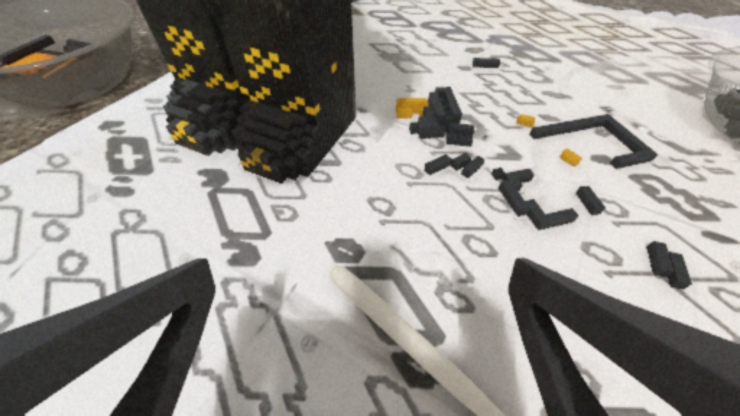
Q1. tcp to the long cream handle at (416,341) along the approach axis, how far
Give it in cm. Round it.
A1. About 3 cm.

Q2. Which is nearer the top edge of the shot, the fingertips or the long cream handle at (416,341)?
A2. The fingertips.

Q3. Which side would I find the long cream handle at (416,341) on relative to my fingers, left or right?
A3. Right.

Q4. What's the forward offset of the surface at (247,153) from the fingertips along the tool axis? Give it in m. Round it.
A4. About 0.15 m.

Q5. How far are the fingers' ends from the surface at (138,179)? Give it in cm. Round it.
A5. About 24 cm.

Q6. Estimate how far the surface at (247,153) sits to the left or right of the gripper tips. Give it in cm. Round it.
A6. Left 9 cm.

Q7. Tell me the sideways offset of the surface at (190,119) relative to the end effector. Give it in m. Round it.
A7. Left 0.14 m.

